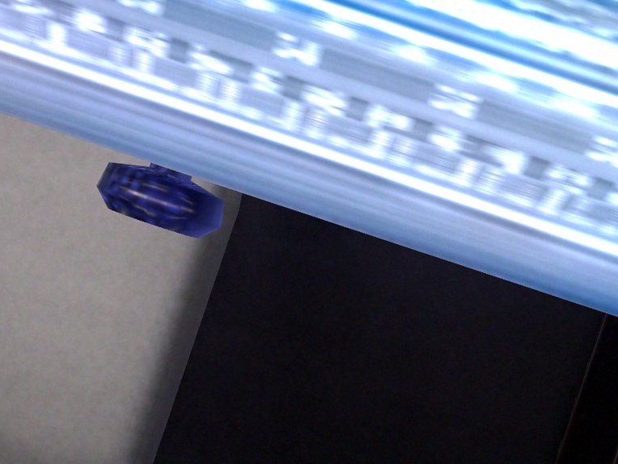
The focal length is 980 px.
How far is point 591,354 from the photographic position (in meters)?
0.85

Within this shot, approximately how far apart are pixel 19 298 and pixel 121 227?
7.7cm

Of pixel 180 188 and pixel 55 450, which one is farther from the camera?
pixel 55 450

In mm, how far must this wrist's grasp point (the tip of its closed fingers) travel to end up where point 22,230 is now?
525

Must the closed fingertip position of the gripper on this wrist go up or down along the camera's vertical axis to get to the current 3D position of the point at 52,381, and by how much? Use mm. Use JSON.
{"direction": "down", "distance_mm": 82}

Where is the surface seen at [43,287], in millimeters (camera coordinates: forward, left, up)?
(604, 166, -34)

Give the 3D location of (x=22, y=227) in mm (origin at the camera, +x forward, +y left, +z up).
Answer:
(604, 179, 3)

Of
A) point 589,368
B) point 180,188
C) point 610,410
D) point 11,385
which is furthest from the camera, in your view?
point 589,368

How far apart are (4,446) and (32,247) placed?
125 millimetres

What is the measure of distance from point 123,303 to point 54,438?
3.74 inches

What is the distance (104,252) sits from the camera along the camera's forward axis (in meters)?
0.60

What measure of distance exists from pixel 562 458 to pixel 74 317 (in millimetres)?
461

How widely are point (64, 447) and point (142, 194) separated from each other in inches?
17.55

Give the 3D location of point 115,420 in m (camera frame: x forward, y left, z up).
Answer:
(0.605, 0.121, -0.118)

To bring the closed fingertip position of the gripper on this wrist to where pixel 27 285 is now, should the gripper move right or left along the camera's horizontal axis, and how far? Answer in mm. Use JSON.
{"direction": "left", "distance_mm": 177}

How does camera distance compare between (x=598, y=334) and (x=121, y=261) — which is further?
(x=598, y=334)

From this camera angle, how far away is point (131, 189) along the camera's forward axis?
200mm

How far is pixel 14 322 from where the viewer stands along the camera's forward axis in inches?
23.78

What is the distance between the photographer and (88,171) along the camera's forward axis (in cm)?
60.5

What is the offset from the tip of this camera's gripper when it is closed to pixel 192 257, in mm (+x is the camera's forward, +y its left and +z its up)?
(501, 74, -5)

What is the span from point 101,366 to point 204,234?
16.41 inches

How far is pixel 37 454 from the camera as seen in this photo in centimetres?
60.4

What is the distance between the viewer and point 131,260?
606mm

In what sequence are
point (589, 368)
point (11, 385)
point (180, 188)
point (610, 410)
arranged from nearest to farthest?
point (180, 188), point (11, 385), point (610, 410), point (589, 368)

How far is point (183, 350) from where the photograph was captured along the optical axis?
698 mm

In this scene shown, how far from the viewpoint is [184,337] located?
2.200 feet

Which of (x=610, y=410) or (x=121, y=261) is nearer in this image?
(x=121, y=261)
